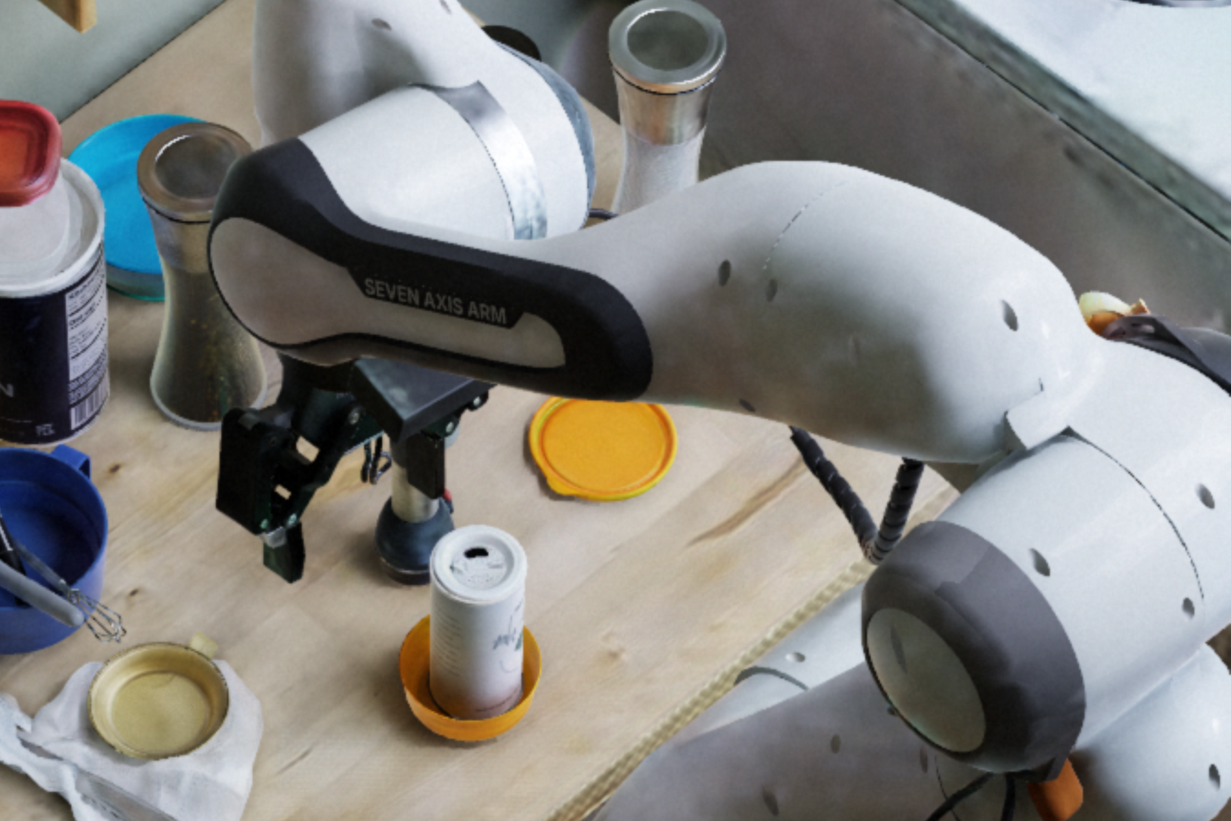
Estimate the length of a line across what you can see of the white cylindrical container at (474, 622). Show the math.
Physical size ≈ 4.8 cm
Edge pixels: (430, 621), (522, 624)
Size in pixels = sqrt((522 - 430)^2 + (624 - 621)^2) = 92 px
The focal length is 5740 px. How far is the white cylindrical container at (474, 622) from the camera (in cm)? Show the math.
Distance from the camera = focal length * physical size / size in pixels = 5740 * 4.8 / 92 = 299.5 cm
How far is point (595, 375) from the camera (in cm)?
238.1
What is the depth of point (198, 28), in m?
3.33
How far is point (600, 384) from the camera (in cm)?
238.3
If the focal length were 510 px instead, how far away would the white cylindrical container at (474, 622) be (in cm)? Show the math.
Distance from the camera = focal length * physical size / size in pixels = 510 * 4.8 / 92 = 26.6 cm
